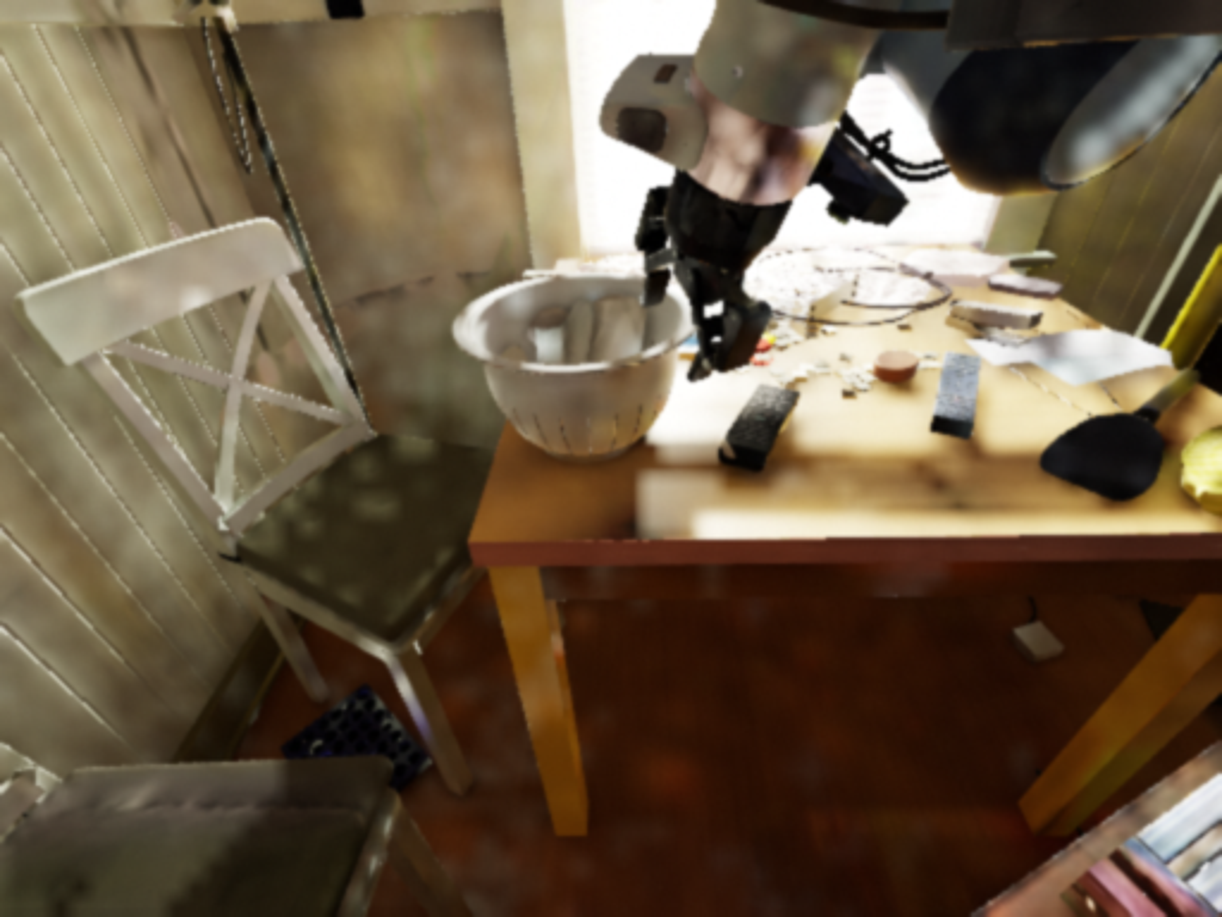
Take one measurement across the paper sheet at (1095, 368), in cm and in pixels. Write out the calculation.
Actual size ≈ 17.3 cm
Endpoints: (1047, 372), (1171, 363)
Apparent size = √((1171 − 1047)² + (372 − 363)²) = 124 px
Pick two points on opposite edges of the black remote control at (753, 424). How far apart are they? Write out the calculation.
Actual size ≈ 5.5 cm
Endpoints: (737, 416), (777, 437)
Apparent size = √((777 − 737)² + (437 − 416)²) = 45 px
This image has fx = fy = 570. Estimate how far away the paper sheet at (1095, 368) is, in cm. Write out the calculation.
Depth = focal length × actual size ÷ apparent size = 570 × 17.3 ÷ 124 = 79.5 cm
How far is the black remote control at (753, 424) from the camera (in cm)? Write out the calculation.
Depth = focal length × actual size ÷ apparent size = 570 × 5.5 ÷ 45 = 69.7 cm
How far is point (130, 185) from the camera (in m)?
0.975
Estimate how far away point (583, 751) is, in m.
1.135
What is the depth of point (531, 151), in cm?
118.2
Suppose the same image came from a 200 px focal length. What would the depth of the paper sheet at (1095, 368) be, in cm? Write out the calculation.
Depth = focal length × actual size ÷ apparent size = 200 × 17.3 ÷ 124 = 27.9 cm
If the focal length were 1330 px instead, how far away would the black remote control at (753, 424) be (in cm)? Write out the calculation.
Depth = focal length × actual size ÷ apparent size = 1330 × 5.5 ÷ 45 = 162.6 cm
